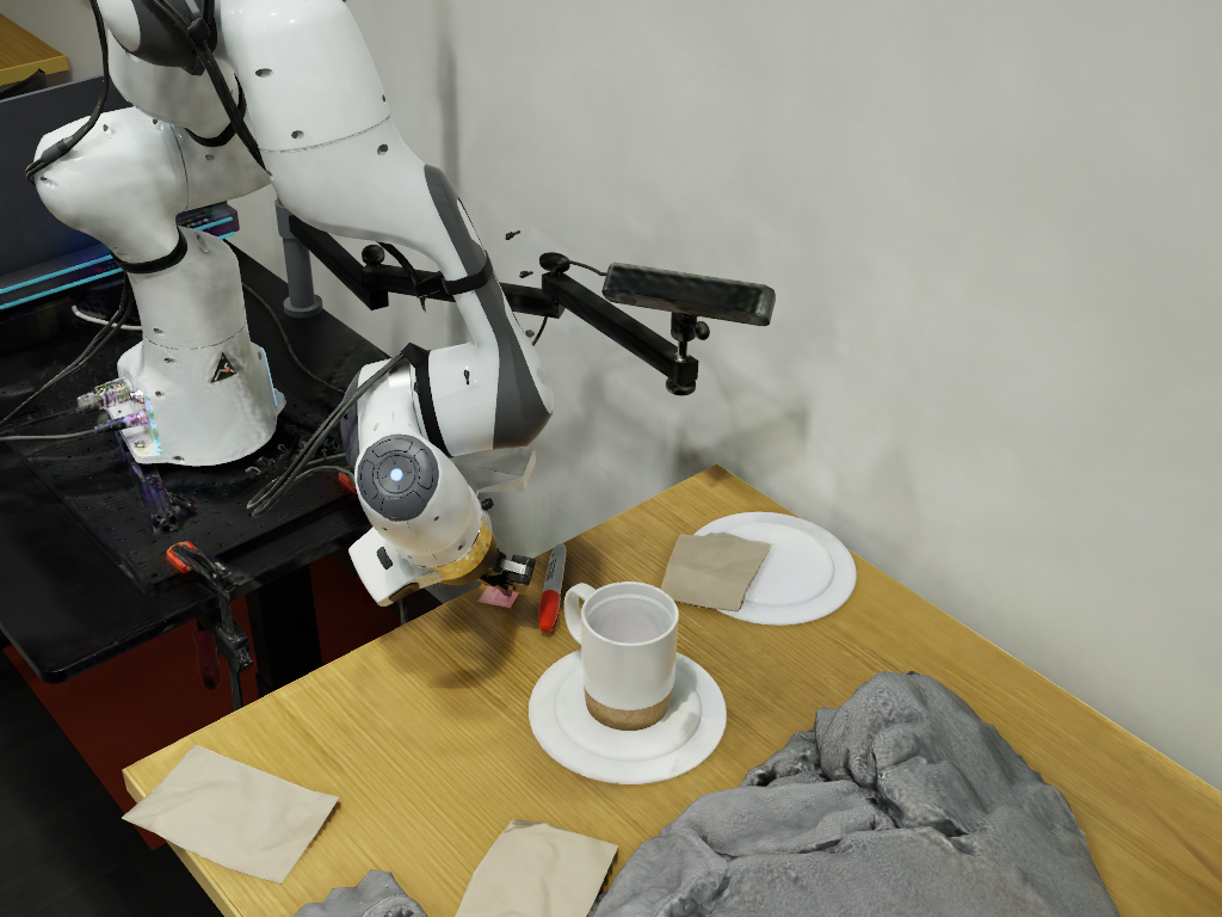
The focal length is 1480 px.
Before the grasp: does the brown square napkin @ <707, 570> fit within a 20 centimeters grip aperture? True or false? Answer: true
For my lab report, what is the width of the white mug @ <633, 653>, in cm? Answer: 9 centimeters
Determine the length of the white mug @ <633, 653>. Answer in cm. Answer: 14 centimeters
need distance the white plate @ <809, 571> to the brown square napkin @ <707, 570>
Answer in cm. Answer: 11 centimeters
